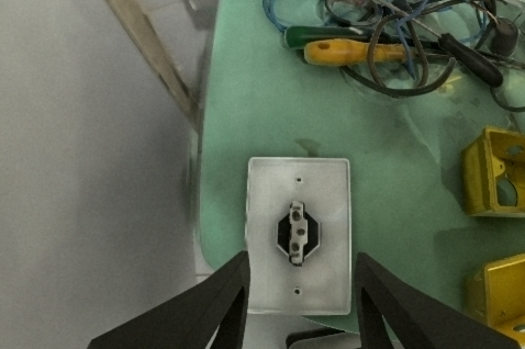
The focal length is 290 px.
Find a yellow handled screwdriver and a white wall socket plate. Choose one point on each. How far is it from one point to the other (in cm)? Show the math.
Yellow handled screwdriver: pixel (331, 51), depth ≈ 22.8 cm
White wall socket plate: pixel (306, 252), depth ≈ 19.6 cm
Offset in the image plane ≈ 16.2 cm
Depth offset = 22.8 - 19.6 = 3.2 cm
Straight-line distance = √(offset in the image plane² + depth offset²) = √(16.2² + 3.2²) = 16.5 cm
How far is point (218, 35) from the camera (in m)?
0.263
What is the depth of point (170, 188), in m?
0.793
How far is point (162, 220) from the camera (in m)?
0.720
